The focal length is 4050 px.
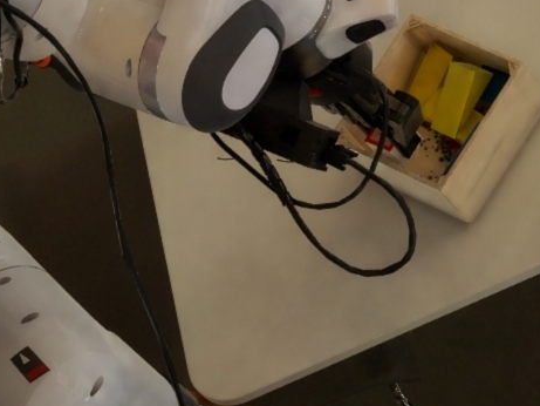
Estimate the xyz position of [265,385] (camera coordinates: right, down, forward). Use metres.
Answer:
(-0.004, 0.155, 3.452)

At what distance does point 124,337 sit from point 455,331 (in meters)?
0.514

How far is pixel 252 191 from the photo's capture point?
3.557 m

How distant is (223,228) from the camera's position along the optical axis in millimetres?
3553

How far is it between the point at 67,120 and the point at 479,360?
680mm

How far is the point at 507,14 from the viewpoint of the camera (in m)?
3.517

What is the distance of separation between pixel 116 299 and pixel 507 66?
651mm

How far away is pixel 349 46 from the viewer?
326.3 centimetres

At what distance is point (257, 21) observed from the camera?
124.66 inches

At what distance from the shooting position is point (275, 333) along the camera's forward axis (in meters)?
3.473

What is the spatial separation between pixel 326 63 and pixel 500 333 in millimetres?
1051

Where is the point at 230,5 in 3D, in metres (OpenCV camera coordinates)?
(-0.031, -0.154, 3.162)

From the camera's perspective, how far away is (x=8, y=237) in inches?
123.22

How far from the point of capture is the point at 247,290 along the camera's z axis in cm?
350.8

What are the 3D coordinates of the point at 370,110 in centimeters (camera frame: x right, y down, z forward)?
(8.3, -7.6, 335.2)

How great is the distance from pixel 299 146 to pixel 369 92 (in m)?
0.111

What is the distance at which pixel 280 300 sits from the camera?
348.7 cm
